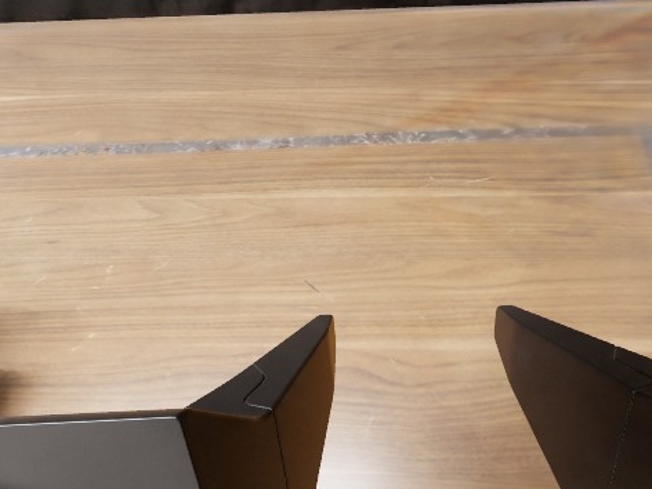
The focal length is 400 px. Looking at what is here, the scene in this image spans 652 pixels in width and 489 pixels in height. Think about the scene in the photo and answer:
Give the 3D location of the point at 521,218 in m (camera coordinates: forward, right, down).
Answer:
(0.411, 0.210, -0.026)

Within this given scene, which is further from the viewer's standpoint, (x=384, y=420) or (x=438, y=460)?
(x=384, y=420)

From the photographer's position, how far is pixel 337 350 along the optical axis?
367 mm

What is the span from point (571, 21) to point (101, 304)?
69.7cm

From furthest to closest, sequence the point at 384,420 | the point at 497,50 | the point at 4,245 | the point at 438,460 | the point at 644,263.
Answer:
1. the point at 497,50
2. the point at 4,245
3. the point at 644,263
4. the point at 384,420
5. the point at 438,460

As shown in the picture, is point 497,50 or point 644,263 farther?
point 497,50

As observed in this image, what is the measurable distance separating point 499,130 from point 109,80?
0.53 m

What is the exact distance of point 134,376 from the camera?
384mm

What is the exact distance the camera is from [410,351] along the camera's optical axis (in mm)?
355

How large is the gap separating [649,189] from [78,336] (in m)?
0.61

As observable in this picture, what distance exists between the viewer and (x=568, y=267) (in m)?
0.37

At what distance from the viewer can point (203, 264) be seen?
0.44 m

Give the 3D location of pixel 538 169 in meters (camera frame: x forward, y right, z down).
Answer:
(0.441, 0.242, -0.084)

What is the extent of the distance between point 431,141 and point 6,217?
50.2 cm

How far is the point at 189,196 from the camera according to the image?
0.49m

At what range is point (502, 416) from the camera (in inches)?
12.33

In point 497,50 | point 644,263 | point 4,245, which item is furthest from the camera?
point 497,50

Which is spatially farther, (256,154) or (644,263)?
(256,154)

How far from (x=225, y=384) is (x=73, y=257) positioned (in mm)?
470

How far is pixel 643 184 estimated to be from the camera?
41.1 cm

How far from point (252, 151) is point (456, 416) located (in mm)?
379

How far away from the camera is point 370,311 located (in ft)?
1.25

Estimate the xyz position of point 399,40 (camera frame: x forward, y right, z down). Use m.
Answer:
(0.587, 0.108, -0.282)
